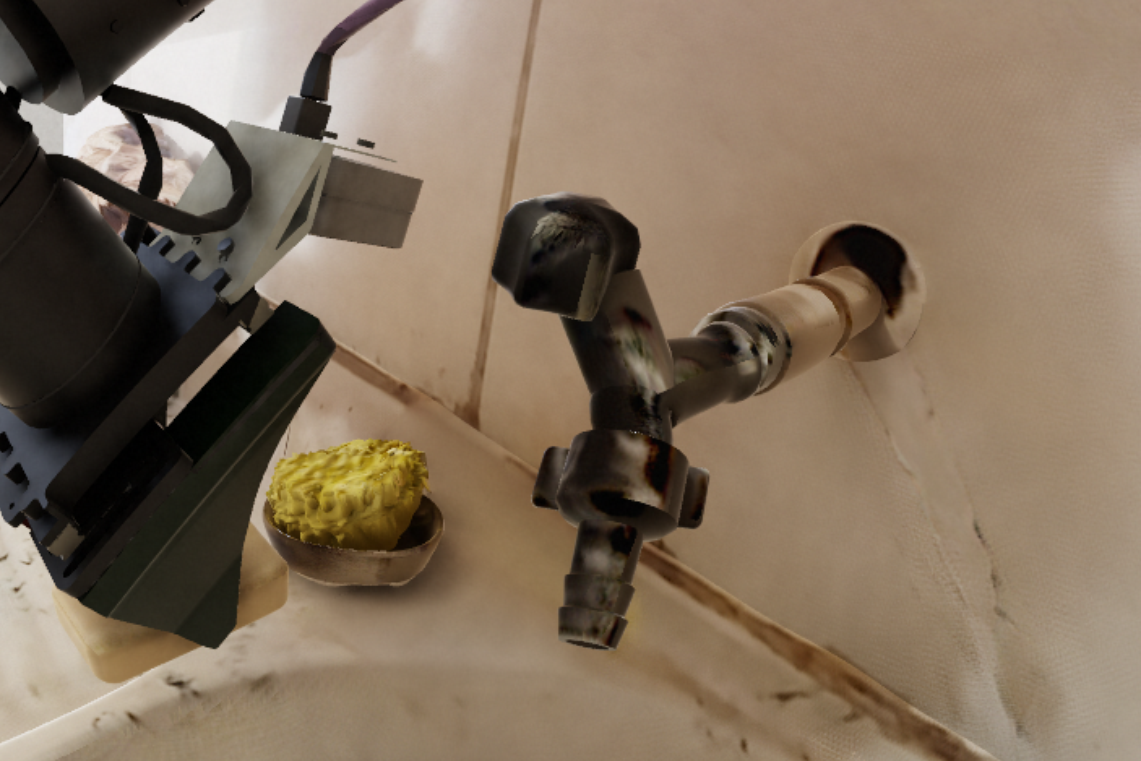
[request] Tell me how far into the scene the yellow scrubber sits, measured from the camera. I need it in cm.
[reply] approximately 34.5cm
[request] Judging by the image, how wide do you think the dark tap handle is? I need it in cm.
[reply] approximately 2.8cm
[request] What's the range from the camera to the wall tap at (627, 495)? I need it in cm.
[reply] approximately 13.8cm
